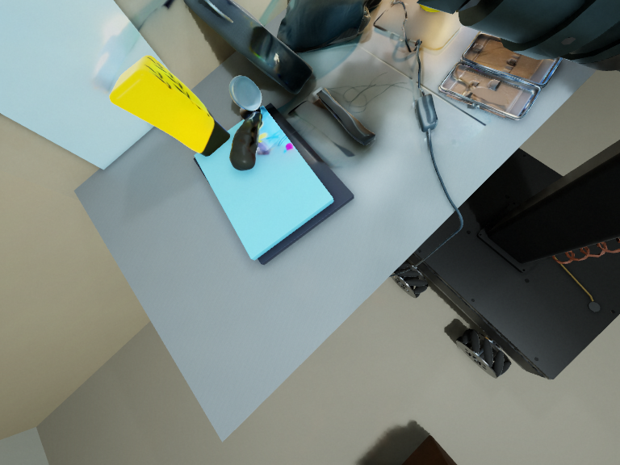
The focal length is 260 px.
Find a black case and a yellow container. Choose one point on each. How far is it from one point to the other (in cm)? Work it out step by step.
Black case: at (236, 19), depth ~ 42.6 cm
Yellow container: at (149, 95), depth ~ 42.2 cm
Gap in the image plane ~ 19.0 cm
Depth gap = 42.6 - 42.2 = 0.4 cm
Straight-line distance = sqrt(gap in the image plane**2 + depth gap**2) = sqrt(19.0**2 + 0.4**2) = 19.0 cm
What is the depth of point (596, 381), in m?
0.918
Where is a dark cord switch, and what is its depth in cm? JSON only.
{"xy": [427, 110], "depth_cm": 49.5}
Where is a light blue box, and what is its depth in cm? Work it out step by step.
Pixel: (288, 187)
Edge pixels: (223, 208), (299, 152)
Size in the image = sqrt((299 - 223)**2 + (208 - 152)**2) = 94 px
Real size ~ 18.5 cm
Distance = focal length * real size / size in the image = 260 * 18.5 / 94 = 51.2 cm
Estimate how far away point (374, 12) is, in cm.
61.8
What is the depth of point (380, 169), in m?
0.500
